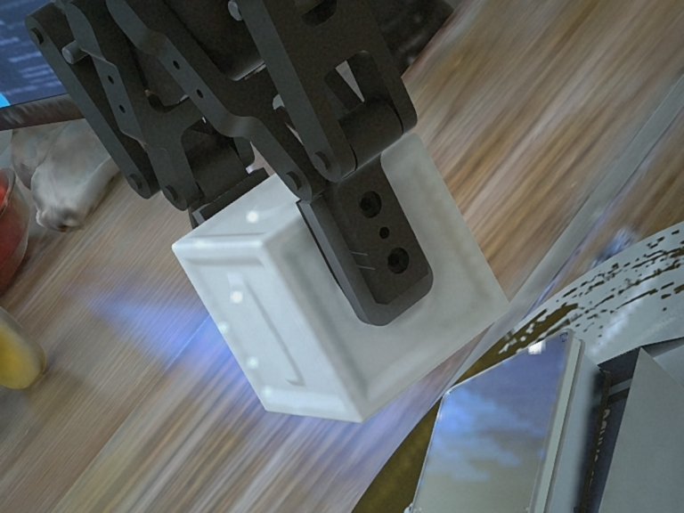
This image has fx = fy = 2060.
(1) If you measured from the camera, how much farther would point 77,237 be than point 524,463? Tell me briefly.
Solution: Around 83.1 cm, I think.
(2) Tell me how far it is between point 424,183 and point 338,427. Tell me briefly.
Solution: Approximately 30.0 cm.
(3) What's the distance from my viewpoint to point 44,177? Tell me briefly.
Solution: 140.7 cm.
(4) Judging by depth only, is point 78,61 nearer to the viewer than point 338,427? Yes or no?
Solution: yes
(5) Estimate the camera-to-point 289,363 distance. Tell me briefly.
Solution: Looks like 51.9 cm.
